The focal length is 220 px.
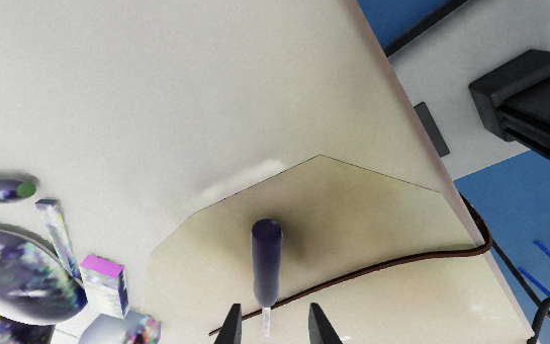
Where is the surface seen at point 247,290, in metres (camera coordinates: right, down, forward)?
(-0.018, 0.072, 0.132)

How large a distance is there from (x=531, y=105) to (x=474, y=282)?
0.563 meters

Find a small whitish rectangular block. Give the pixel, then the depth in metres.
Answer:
(113, 289), 0.133 metres

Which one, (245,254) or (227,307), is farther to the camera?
(227,307)

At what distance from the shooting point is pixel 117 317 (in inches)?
6.36

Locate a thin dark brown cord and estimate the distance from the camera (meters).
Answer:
(460, 253), 0.089 meters

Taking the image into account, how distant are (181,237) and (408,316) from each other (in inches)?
5.31

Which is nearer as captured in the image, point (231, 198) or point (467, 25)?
point (231, 198)

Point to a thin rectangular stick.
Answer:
(62, 243)

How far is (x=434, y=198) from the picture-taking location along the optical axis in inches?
3.09

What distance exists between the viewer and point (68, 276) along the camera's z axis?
13.3 cm

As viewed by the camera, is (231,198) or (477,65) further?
(477,65)

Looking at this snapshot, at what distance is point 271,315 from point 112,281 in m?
0.102

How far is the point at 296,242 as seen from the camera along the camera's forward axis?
0.100 metres

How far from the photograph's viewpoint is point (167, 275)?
0.131 metres

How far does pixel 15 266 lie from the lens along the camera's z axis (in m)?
0.109

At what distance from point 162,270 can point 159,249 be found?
0.023m

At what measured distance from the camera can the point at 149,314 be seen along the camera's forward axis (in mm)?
172

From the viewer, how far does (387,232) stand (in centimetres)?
9.1

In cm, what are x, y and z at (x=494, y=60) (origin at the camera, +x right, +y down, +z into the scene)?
(51.0, -26.2, 52.3)

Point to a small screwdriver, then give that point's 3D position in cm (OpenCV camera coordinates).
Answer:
(268, 261), at (-0.3, 3.6, 8.7)
